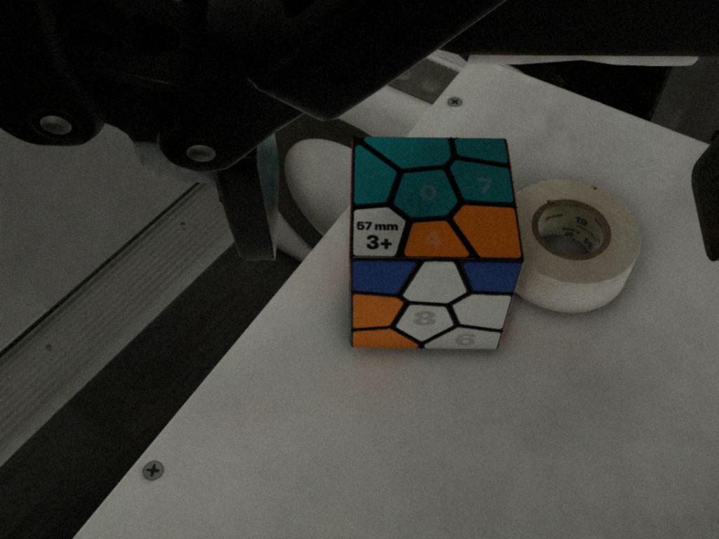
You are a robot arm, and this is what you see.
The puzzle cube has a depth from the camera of 26.4 cm.
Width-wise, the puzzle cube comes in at 5.7 cm.
